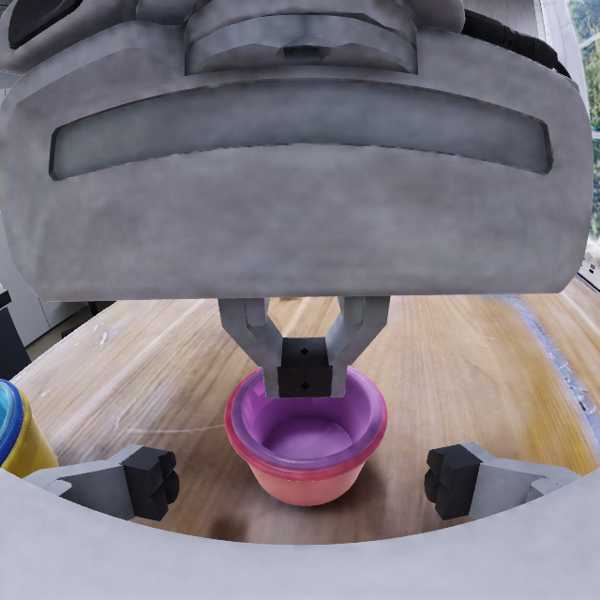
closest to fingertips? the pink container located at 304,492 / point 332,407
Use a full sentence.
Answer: When the pink container located at 304,492 and point 332,407 are compared by distance to the fingertips, the closer is the pink container located at 304,492.
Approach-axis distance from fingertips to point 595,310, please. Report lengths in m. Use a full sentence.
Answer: To be level with point 595,310, the gripper must still advance 0.182 metres.
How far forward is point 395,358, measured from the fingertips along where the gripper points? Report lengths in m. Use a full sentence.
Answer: Depth-wise, along the approach, point 395,358 lies in front of the fingers by 0.136 metres.
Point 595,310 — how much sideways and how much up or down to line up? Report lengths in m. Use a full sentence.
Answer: Before approaching point 595,310, the arm must first move 0.386 metres right and 0.049 metres up.
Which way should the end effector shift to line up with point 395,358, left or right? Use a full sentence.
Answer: For alignment with point 395,358, the direction of travel is right.
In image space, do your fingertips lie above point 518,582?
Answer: Yes.
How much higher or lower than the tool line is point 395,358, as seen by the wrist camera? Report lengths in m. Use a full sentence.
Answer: In the tool frame, the up-or-down offset from the tool line to point 395,358 is 0.017 metres up.
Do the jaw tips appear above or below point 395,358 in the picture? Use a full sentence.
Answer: In the picture, the jaw tips are below point 395,358.
